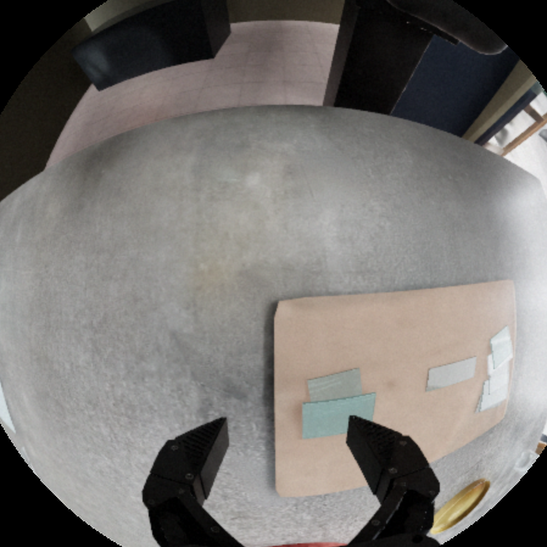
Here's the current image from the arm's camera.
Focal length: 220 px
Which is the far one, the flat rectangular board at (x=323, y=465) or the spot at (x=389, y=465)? The flat rectangular board at (x=323, y=465).
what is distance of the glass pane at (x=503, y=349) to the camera 17.0 cm.
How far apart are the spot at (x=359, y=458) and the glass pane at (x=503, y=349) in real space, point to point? 27.1 cm.
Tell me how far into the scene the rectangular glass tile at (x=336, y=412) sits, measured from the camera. 17.2 cm.
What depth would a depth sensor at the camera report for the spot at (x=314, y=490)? 16.2 cm.
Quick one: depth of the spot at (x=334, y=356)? 18.6 cm.
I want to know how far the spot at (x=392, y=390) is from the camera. 17.9 cm.
